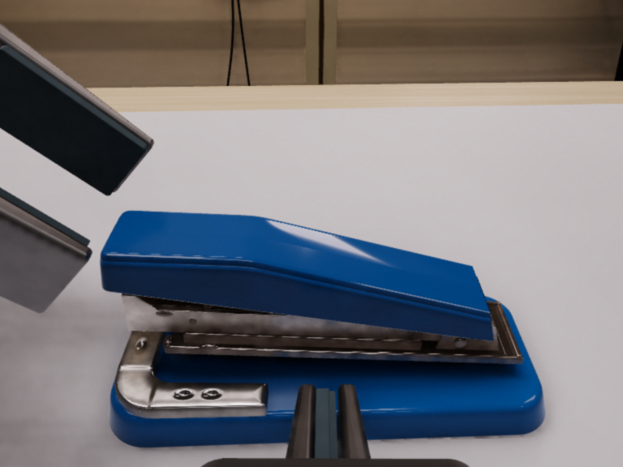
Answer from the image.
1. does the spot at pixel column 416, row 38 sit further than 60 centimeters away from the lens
Yes
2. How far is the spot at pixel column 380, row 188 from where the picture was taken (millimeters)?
Its depth is about 267 millimeters.
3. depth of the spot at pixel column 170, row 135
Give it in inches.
12.5 inches, roughly.
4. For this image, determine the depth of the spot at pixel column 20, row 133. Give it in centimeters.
Estimated at 14.6 centimeters.
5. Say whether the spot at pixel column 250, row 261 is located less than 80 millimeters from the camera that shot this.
No
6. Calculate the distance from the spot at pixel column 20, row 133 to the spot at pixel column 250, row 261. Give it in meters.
That's roughly 0.075 meters.
